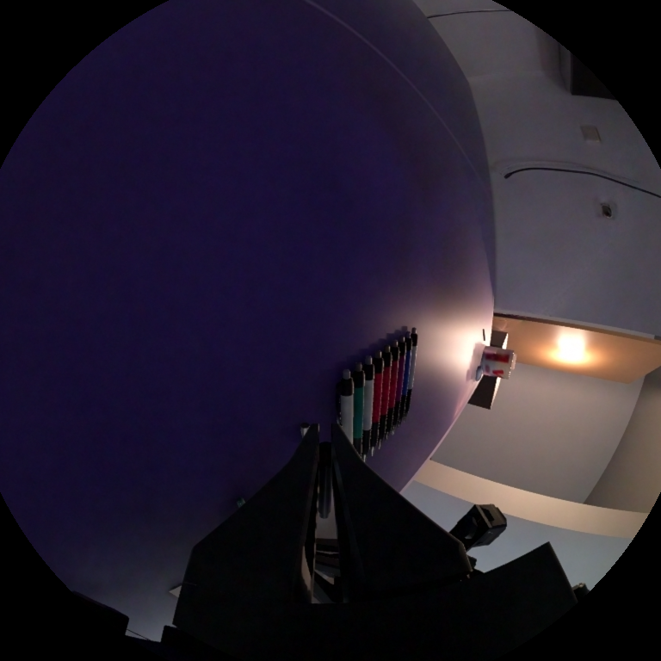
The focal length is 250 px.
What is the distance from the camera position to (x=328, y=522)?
9.95 inches

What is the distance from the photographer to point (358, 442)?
25.0cm

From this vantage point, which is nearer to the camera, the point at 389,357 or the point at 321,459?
the point at 321,459

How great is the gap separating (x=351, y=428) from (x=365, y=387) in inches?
1.68

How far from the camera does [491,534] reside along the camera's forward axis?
4.24 inches

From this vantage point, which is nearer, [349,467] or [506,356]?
[349,467]

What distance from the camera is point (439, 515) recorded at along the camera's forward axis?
138.2 centimetres

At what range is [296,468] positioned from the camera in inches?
2.48

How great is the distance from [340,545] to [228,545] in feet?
0.180

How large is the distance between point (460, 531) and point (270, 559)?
0.165 metres

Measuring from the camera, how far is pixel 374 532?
0.037 metres

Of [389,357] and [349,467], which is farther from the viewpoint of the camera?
[389,357]

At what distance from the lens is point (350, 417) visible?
9.01 inches

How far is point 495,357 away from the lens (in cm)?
83.5

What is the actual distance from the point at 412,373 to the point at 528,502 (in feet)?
5.798

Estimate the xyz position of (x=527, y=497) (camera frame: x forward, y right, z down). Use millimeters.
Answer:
(1074, 1327, 1129)

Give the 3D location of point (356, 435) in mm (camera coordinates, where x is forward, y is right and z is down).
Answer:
(247, 27, 110)

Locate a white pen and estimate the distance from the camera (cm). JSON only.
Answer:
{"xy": [340, 388], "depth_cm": 22.0}
